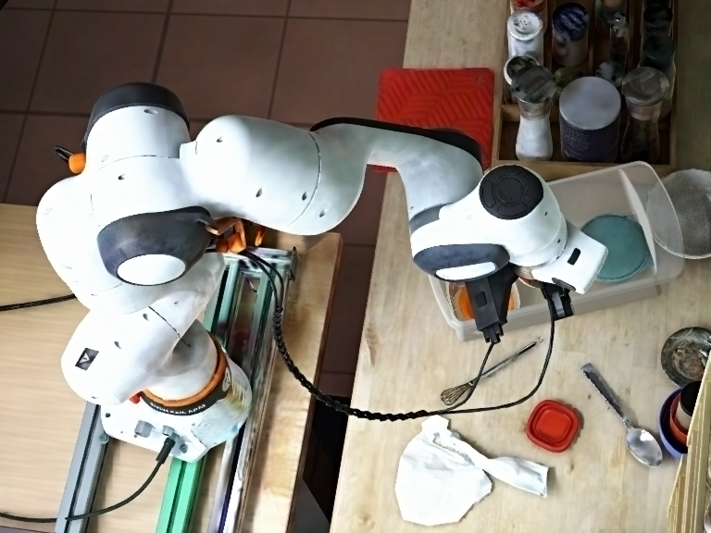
* **the dark canister at (593, 146) z distance from camera:** 6.6 ft
* **the pepper mill at (642, 137) depth value:** 6.6 ft
* **the spoon at (650, 451) range from camera:** 6.2 ft
